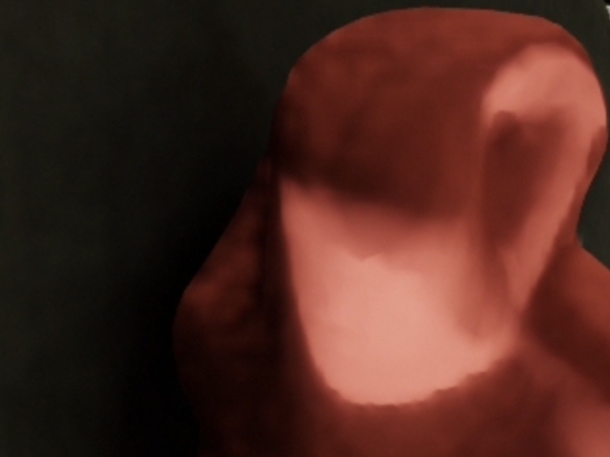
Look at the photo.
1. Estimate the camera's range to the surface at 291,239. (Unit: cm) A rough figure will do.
15
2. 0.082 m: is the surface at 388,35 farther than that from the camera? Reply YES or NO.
YES
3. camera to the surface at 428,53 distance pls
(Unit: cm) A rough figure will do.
15
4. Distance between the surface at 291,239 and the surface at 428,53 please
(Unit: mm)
28
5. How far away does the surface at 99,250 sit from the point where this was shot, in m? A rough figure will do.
0.18
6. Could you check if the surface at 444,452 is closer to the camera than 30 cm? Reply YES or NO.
YES
